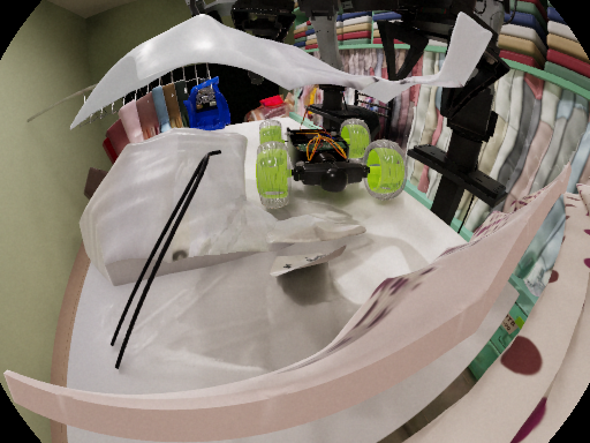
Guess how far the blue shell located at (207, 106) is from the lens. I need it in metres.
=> 0.46 m
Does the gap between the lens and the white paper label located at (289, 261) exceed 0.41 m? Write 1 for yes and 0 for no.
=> 0
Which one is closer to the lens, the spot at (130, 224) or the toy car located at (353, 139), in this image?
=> the spot at (130, 224)
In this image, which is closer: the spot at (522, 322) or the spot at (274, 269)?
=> the spot at (274, 269)
